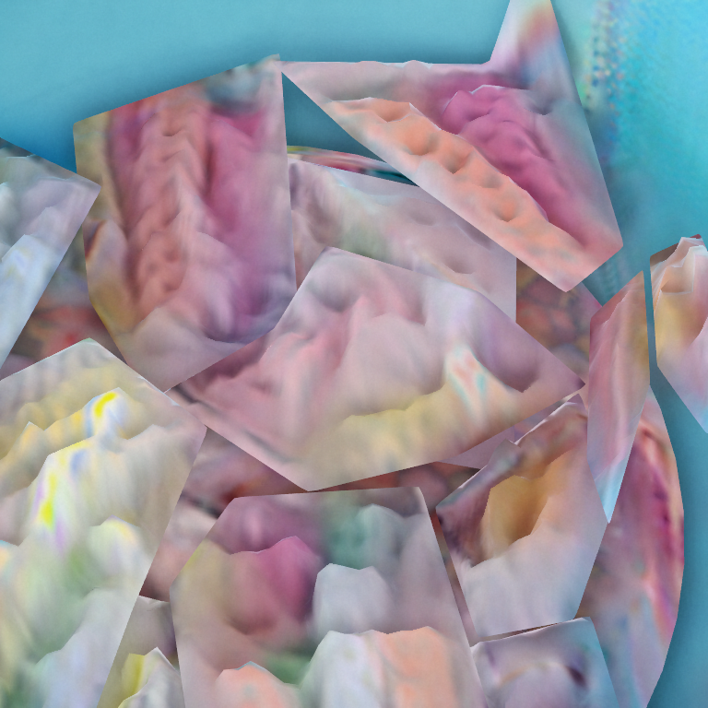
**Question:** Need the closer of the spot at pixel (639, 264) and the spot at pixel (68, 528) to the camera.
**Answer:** the spot at pixel (68, 528)

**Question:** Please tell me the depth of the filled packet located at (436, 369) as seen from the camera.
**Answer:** about 451 mm

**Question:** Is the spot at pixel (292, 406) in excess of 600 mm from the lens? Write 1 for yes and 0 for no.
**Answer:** 0

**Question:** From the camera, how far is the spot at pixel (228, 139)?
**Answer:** about 482 mm

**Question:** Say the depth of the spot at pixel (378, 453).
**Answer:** about 443 mm

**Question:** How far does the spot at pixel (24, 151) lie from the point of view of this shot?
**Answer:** about 478 mm

